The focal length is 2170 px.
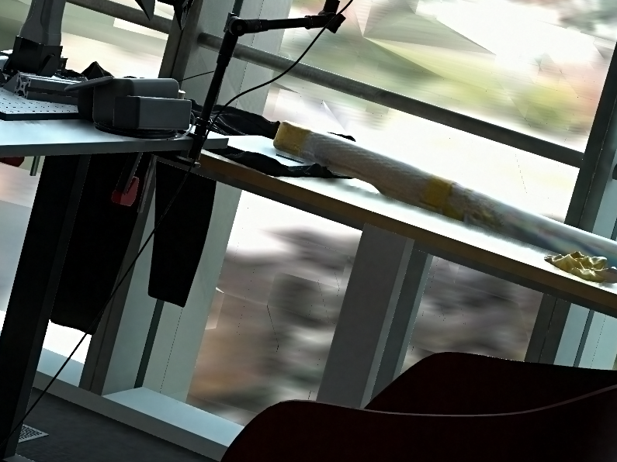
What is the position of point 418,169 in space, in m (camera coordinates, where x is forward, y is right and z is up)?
(4.393, 0.223, 0.125)

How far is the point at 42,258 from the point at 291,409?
1.360m

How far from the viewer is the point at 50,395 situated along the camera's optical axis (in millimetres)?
5077

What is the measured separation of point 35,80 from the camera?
3939mm

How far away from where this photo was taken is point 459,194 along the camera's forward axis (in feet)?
14.242

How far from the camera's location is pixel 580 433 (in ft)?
9.868

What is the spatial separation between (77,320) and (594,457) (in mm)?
1633

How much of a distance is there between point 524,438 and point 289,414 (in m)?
0.332

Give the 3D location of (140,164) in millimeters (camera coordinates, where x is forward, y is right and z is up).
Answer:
(4386, -339, 134)

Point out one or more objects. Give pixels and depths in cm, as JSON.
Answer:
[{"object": "long white roll", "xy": [405, 175], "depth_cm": 437.9}, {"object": "dark grey rounded box", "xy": [118, 102], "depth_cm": 388.5}, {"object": "yellow wrapper", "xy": [571, 264], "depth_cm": 408.6}]

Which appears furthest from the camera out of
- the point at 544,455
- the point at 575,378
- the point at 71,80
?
the point at 71,80

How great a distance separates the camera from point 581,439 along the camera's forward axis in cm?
301.6

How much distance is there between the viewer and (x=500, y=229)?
14.150 feet

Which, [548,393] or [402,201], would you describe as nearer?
[548,393]

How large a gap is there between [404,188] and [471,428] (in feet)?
4.774

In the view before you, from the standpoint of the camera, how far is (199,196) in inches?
191.09

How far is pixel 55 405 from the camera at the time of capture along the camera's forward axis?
5006 mm

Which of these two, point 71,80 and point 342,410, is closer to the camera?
point 342,410
